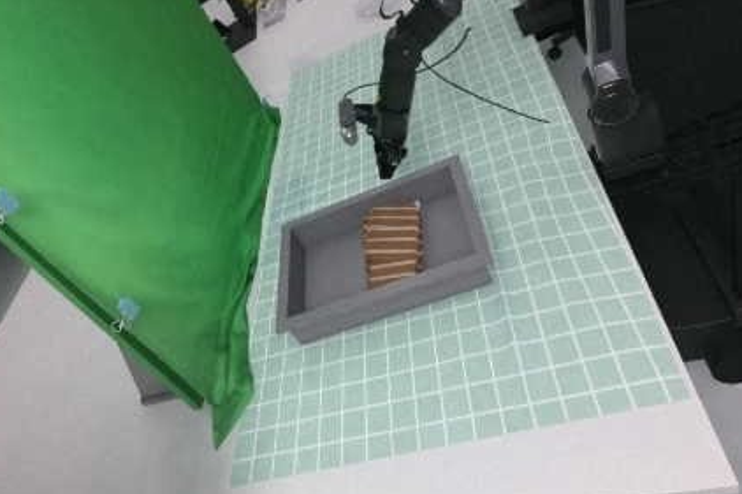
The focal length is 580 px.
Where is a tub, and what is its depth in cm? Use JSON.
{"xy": [310, 271], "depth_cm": 113.5}
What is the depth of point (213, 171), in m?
1.289
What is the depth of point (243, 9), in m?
2.226
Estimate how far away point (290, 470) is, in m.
0.859
